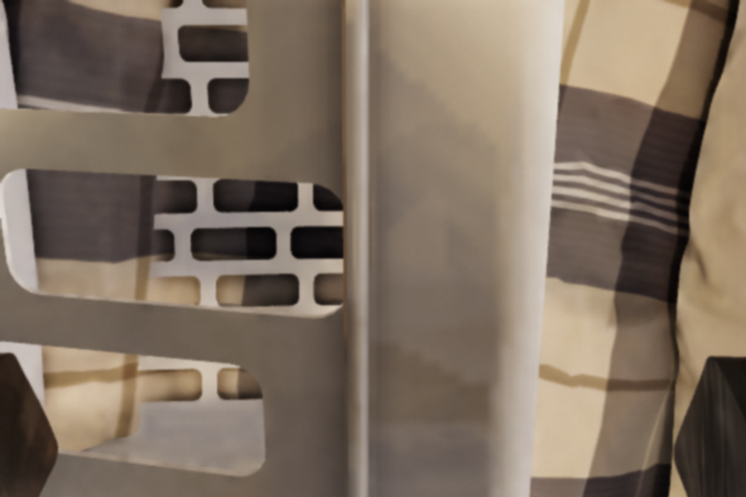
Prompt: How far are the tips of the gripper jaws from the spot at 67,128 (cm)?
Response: 6.3

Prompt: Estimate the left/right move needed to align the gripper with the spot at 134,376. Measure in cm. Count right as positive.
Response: -17.8

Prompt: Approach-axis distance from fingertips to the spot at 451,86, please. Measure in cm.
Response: 0.6

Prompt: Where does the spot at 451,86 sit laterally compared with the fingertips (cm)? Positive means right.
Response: 1.1

